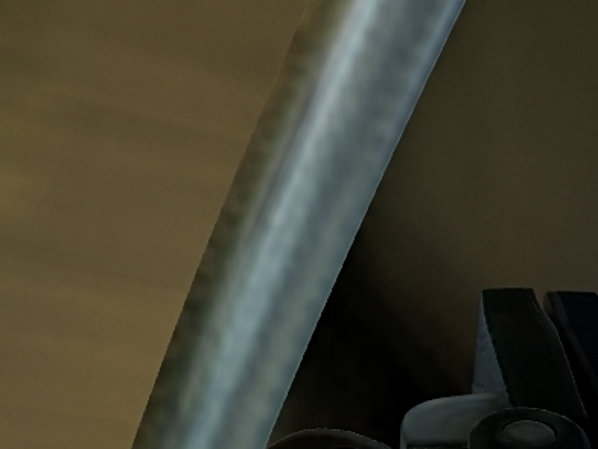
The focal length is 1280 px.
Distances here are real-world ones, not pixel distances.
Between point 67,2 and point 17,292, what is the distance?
24.4 centimetres

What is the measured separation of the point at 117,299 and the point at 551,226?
0.850 metres

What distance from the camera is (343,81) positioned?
20.1cm

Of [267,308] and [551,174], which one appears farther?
[551,174]

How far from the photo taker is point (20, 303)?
1048 mm

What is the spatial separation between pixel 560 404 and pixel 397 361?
0.160 metres

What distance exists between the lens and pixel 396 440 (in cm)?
28.6

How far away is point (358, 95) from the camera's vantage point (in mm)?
201

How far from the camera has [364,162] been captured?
207mm

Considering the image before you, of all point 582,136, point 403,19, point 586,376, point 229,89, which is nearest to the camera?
point 586,376

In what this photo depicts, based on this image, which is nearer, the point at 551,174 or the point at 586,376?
the point at 586,376

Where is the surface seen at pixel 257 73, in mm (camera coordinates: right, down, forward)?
(-33, -120, 1022)

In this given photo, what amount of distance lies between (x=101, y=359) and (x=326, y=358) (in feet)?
2.597

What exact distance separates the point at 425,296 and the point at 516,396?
15.2 cm

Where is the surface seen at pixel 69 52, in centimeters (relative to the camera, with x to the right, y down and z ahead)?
(-17.2, -12.9, 96.8)

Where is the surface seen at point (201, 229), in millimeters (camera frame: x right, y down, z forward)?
(-81, 4, 1069)

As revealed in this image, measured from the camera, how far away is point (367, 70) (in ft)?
0.656

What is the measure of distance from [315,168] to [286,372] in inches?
1.51

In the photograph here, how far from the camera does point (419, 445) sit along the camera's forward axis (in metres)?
0.132

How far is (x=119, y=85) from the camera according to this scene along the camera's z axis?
99.2 centimetres

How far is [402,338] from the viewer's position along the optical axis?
29.4cm

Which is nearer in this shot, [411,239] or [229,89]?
[411,239]

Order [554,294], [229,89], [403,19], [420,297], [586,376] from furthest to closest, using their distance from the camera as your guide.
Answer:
[229,89]
[420,297]
[403,19]
[554,294]
[586,376]
